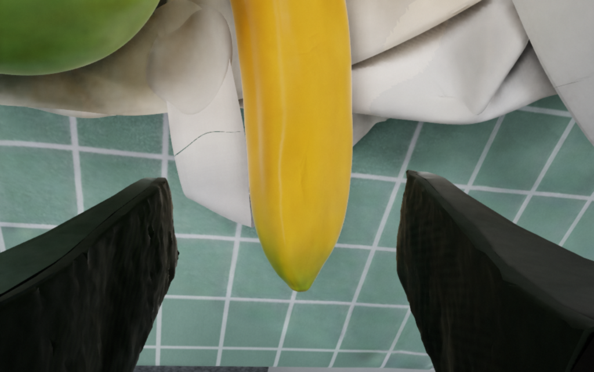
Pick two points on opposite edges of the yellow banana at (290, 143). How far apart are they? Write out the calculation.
Real size ≈ 3.4 cm
Endpoints: (246, 148), (352, 137)
Size in the image = √((352 − 246)² + (148 − 137)²) = 107 px
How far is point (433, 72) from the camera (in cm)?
15.7
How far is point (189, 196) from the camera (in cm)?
17.4
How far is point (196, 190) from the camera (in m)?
0.172
